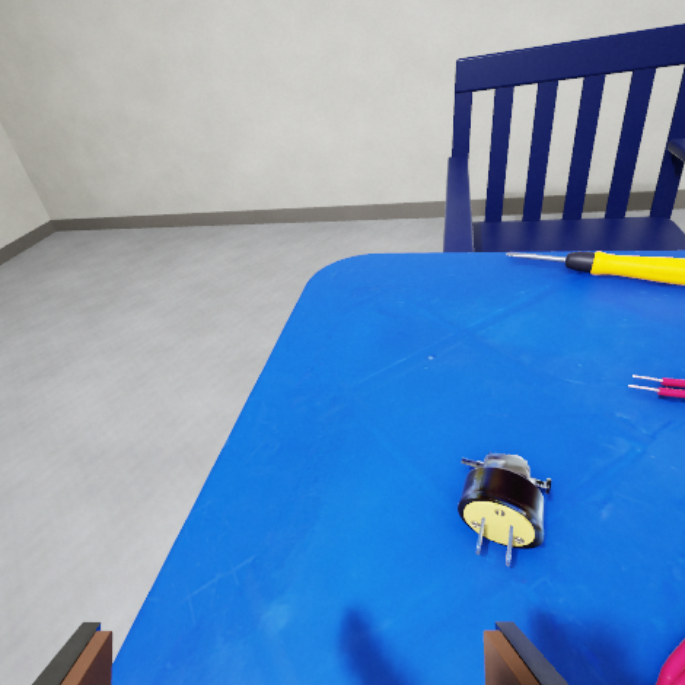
Input: Do I correct left or right to get aligned with the red twisted wires located at (684, 666)?
Output: Right.
Input: Would a 20 centimetres advance of the TCP along its approach vector fall short of the spot at (491, 493)? Return a boolean.
Output: False
Input: If the gripper moves 15 centimetres in the direction it points, is it still short of the black plug located at (500, 481), or not? Return a boolean.
Output: False
Input: depth of the red twisted wires located at (684, 666)
Answer in cm. Write numbers in words.
Output: Sixteen centimetres.
